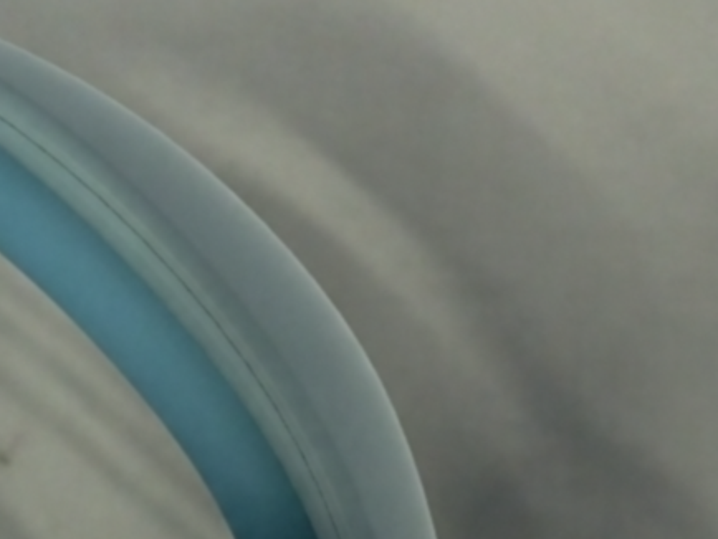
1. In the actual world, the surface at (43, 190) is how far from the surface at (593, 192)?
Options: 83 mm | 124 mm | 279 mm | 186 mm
124 mm
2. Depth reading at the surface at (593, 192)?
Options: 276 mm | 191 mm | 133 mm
191 mm
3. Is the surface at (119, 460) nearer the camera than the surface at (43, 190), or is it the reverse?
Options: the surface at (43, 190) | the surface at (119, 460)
the surface at (43, 190)
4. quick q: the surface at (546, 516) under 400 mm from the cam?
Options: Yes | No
Yes
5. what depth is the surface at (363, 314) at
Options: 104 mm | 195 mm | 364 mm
195 mm
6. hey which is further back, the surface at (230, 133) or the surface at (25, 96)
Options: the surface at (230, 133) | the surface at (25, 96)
the surface at (230, 133)
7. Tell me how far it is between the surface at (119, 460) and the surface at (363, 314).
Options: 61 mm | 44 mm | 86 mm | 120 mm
61 mm
